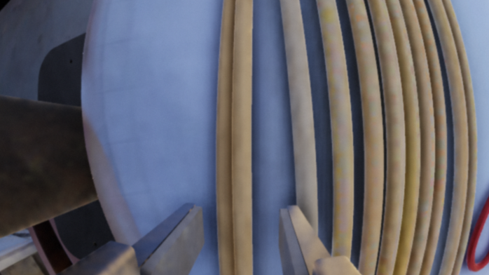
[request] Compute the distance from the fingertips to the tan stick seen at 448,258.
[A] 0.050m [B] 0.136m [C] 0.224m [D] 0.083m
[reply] [B] 0.136m
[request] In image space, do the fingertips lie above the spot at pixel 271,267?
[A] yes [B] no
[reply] [A] yes
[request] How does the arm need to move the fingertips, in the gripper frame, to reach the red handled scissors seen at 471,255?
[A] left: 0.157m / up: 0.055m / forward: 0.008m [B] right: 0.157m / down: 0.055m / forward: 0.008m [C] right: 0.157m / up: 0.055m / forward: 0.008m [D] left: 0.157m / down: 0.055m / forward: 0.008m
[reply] [B] right: 0.157m / down: 0.055m / forward: 0.008m
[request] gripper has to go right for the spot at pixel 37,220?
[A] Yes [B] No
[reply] [B] No
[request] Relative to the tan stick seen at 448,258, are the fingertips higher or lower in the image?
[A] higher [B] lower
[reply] [A] higher
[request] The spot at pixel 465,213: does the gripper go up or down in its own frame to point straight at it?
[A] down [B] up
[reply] [A] down
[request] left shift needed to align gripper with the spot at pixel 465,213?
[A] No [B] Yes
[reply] [A] No
